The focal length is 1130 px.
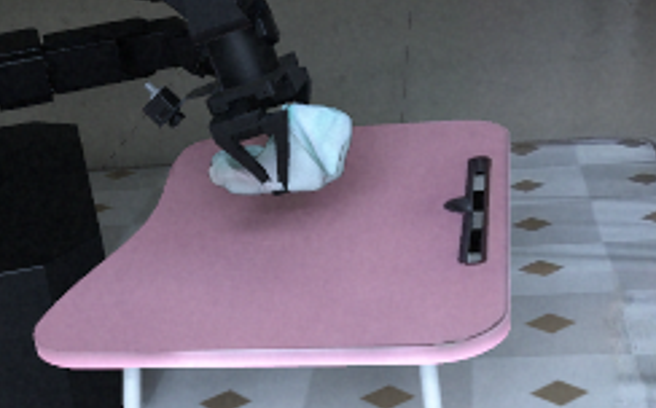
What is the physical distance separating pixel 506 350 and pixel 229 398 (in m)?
0.338

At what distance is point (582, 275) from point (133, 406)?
76.7cm

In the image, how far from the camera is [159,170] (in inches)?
85.30

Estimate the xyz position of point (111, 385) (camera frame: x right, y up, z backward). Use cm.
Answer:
(-23.6, -19.8, -121.1)

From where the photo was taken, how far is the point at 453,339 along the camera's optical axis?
84.5cm

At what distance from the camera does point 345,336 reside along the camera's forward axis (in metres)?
0.866

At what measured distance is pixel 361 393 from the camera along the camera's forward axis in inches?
51.06

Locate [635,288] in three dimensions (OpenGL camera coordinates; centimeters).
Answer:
(40.0, -11.1, -148.5)

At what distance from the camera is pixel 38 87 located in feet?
5.112

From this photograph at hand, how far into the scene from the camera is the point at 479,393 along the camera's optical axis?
127.2 cm

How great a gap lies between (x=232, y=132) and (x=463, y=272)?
0.230 m

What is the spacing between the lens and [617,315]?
1.419 metres

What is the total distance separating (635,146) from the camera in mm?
2003

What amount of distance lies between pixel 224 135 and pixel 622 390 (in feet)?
1.859

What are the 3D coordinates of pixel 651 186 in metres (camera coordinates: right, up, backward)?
(0.515, 0.027, -1.825)

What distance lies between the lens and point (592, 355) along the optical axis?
132.9cm

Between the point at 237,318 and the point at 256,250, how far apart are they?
0.145 meters
